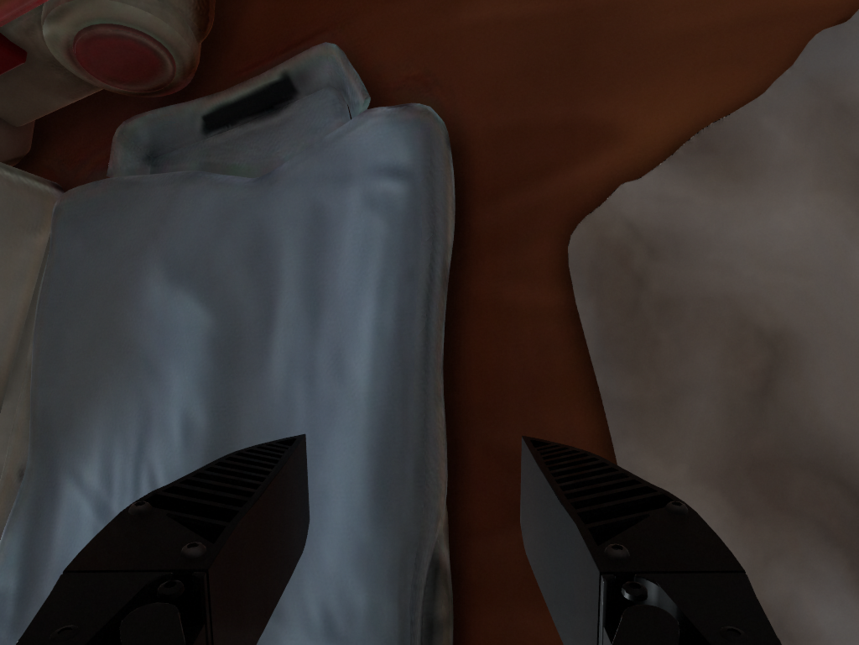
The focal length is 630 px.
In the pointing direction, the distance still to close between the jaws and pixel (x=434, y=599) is 3.5 centimetres.
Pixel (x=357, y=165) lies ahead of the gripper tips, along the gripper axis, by 8.9 centimetres.
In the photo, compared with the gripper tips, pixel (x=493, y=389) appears higher.
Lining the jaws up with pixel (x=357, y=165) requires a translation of 2.3 centimetres left and 8.6 centimetres up.
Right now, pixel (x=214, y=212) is 15.2 centimetres from the gripper tips.
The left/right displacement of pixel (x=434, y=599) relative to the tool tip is 0.5 centimetres right.
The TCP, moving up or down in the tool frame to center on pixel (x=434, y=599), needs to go 5.7 centimetres down.
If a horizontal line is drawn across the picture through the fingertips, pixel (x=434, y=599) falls below it.
